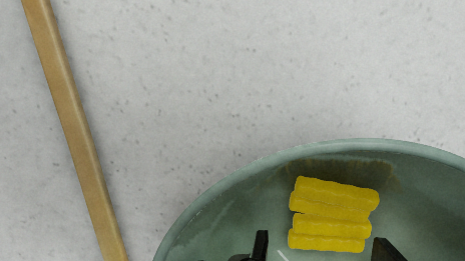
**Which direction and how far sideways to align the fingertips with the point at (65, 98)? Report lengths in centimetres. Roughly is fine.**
left by 15 centimetres

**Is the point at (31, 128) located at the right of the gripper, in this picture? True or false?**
false

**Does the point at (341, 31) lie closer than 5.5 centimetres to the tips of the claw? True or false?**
false

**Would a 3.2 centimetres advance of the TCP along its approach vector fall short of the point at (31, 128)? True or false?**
false

